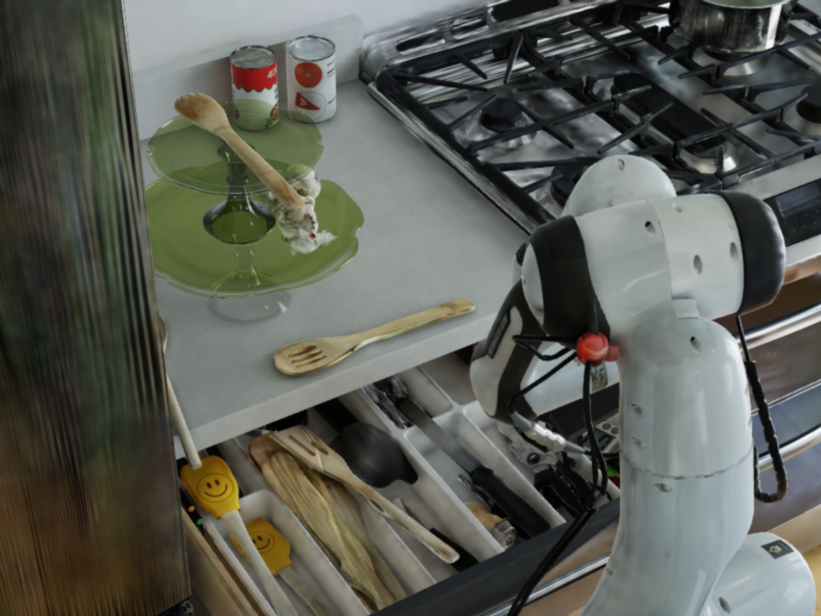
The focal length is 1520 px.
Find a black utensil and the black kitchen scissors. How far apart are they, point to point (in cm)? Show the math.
Black utensil: pixel (376, 449), depth ≈ 196.1 cm
Black kitchen scissors: pixel (578, 481), depth ≈ 195.5 cm
Offset in the image plane ≈ 26.4 cm
Depth offset = 196.1 - 195.5 = 0.6 cm
Straight-line distance = √(offset in the image plane² + depth offset²) = √(26.4² + 0.6²) = 26.4 cm
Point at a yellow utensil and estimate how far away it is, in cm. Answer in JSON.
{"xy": [216, 479], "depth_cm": 190.0}
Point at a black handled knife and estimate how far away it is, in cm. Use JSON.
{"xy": [516, 513], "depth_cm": 191.0}
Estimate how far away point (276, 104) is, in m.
2.34
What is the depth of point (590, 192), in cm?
131.2
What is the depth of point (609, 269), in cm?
120.7
